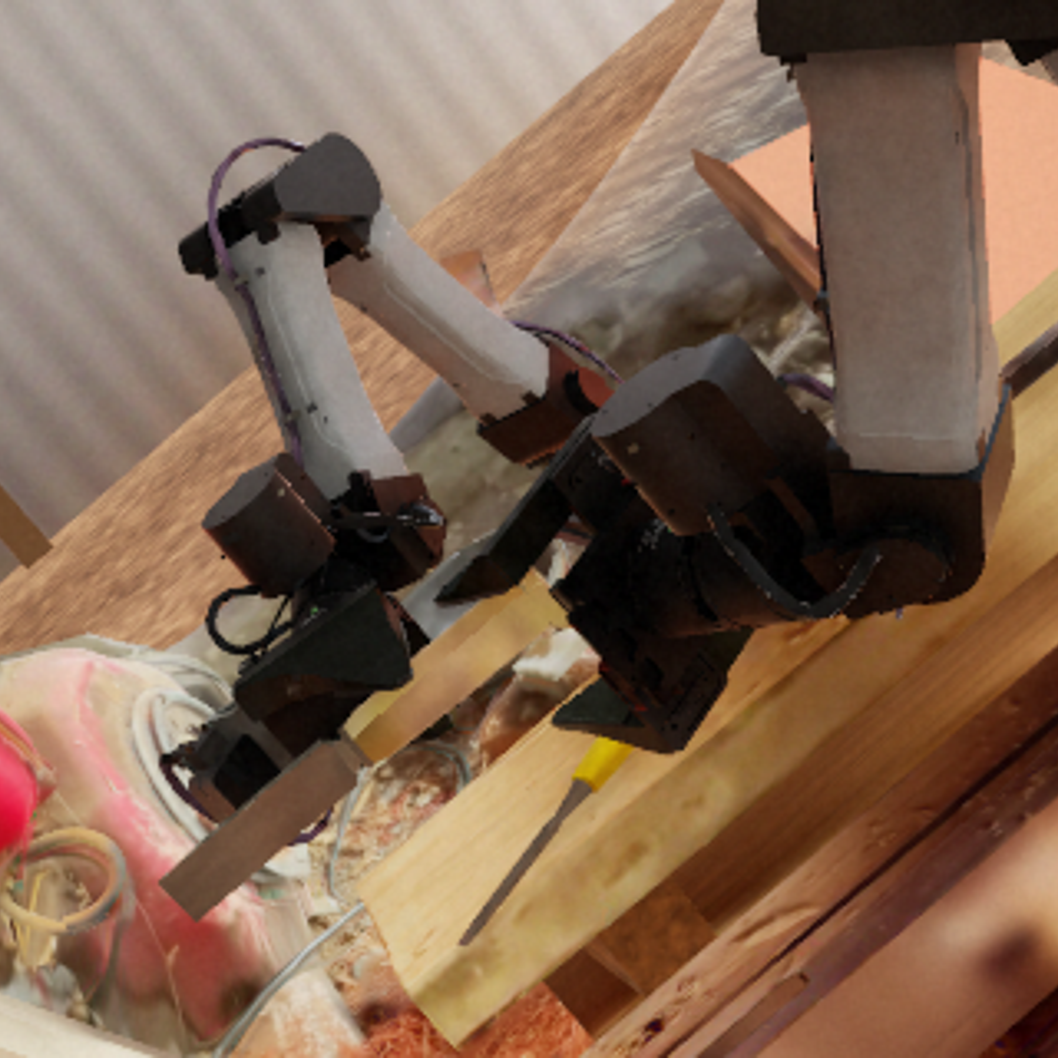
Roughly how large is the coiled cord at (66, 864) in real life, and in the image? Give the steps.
Actual span: about 8.7 cm
Opposite edges: (44, 931), (79, 826)
Span in the image = sqrt((79 - 44)^2 + (931 - 826)^2) = 111 px
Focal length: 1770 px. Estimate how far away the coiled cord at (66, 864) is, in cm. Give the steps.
Depth = focal length * actual span / span in the image = 1770 * 8.7 / 111 = 138.7 cm
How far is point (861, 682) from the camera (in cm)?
109.4
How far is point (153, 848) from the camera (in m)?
1.462
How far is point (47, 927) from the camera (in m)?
1.404
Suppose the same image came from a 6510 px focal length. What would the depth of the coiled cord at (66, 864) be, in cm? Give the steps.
Depth = focal length * actual span / span in the image = 6510 * 8.7 / 111 = 510.2 cm
